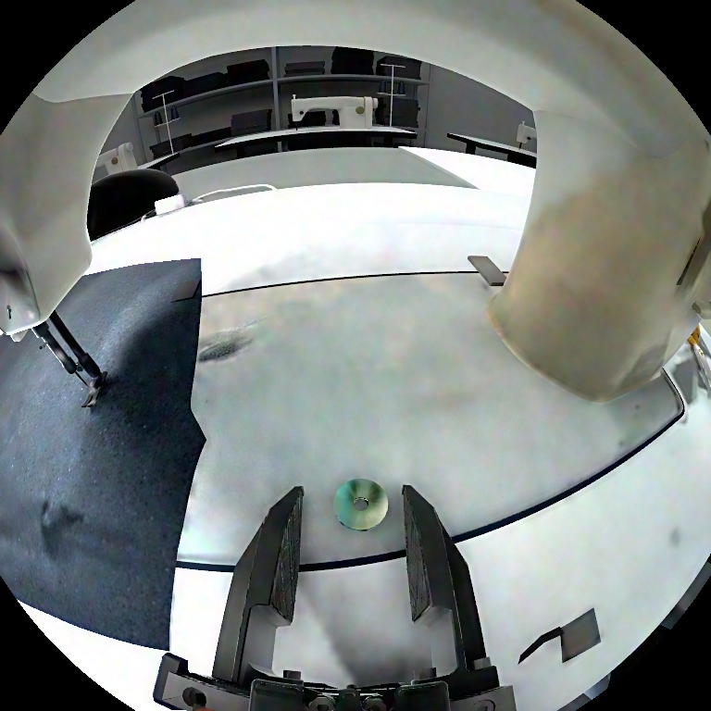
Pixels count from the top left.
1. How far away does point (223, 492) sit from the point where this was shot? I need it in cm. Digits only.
10.6
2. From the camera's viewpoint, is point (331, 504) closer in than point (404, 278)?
Yes.
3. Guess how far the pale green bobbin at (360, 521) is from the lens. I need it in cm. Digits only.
9.4
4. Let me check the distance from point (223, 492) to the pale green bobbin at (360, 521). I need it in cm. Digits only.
6.0
